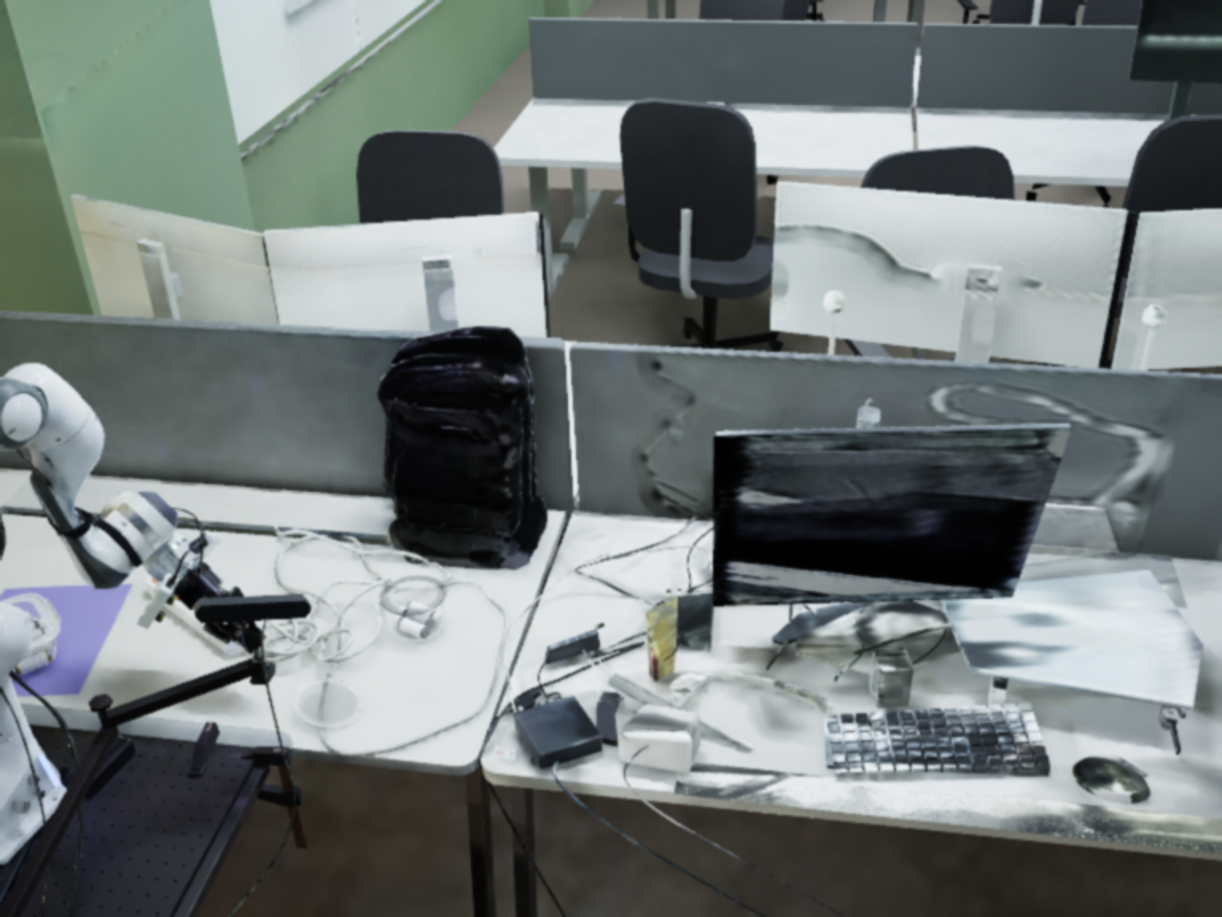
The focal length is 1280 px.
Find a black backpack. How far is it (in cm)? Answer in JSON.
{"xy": [452, 452], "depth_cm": 258.4}
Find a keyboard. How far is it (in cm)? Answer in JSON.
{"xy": [939, 742], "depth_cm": 214.2}
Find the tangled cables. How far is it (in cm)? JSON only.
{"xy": [360, 551], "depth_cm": 266.2}
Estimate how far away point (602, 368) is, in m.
2.595
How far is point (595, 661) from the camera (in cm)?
237.3
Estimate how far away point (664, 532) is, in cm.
271.8
